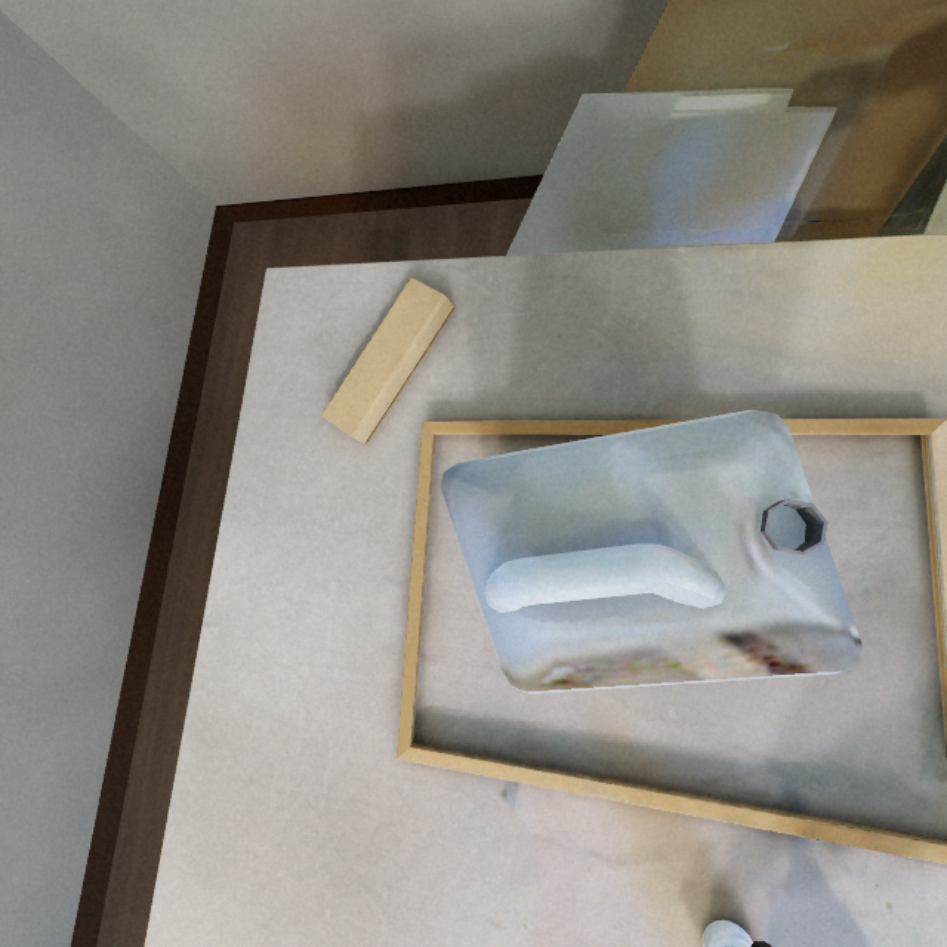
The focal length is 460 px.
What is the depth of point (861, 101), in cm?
73.3
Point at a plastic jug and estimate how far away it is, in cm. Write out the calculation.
Pixel: (583, 571)
Opposite edges: (476, 598), (825, 535)
Span in pixels = √((825 - 476)² + (598 - 535)²) = 355 px
Real span ≈ 16.1 cm
Distance from the camera = focal length × real span / span in pixels = 460 × 16.1 / 355 = 20.9 cm
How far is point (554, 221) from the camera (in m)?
1.012
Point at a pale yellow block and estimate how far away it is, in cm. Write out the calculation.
Pixel: (394, 341)
Opposite edges: (343, 431), (435, 290)
Span in pixels = √((435 - 343)² + (431 - 290)²) = 168 px
Real span ≈ 17.4 cm
Distance from the camera = focal length × real span / span in pixels = 460 × 17.4 / 168 = 47.6 cm
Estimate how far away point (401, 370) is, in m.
0.482
